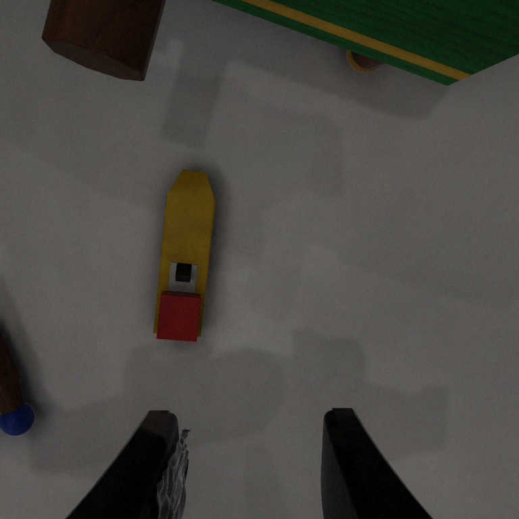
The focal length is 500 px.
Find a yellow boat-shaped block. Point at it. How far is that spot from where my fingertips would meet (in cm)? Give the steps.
Where the fingertips would meet: at (251, 452), depth ≈ 11.0 cm
Yellow boat-shaped block: at (182, 273), depth ≈ 16.3 cm
Ahead = object depth − fingertip depth = 16.3 − 11.0 = 5.3 cm
Right of the fingertips ≈ -2.3 cm
Down from the fingertips ≈ -3.8 cm
Distance = √(ahead² + right² + down²) = √(5.3² + (-2.3)² + (-3.8)²) = 6.9 cm
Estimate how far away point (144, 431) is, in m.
0.097
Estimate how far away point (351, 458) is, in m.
0.087
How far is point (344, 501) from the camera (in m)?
0.084
